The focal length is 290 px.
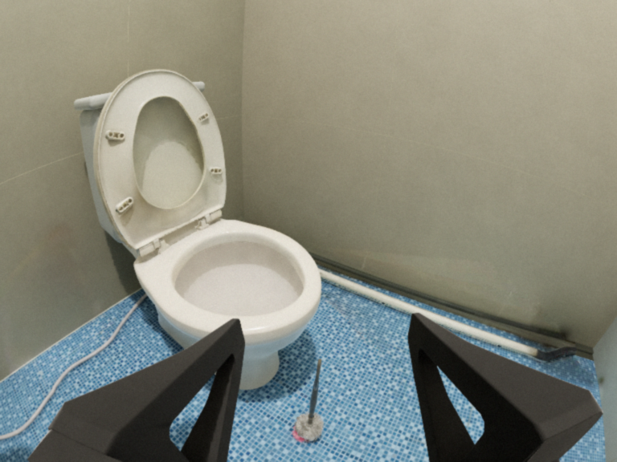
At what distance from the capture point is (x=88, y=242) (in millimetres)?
814

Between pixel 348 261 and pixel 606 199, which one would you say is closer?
pixel 606 199

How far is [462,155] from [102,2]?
4.206 feet

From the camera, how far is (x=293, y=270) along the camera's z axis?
29.44 inches

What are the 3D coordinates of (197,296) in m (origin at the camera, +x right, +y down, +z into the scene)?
(-0.305, 0.180, 0.751)

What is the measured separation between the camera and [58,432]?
31 millimetres

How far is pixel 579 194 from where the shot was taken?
67.6 cm

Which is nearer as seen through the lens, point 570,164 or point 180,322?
point 180,322

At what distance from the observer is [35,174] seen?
1.920 feet

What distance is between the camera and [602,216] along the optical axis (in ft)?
2.102

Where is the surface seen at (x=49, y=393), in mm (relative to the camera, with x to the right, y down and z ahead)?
(-808, 507, 554)

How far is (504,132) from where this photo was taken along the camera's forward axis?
0.761 metres

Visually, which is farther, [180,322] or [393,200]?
[393,200]

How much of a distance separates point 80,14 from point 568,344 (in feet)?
6.955

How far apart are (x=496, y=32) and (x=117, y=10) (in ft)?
3.933

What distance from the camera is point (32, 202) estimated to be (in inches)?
23.50

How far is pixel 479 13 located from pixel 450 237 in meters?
0.805

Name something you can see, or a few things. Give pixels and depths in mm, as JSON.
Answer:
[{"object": "white hose", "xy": [59, 380], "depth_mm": 607}]
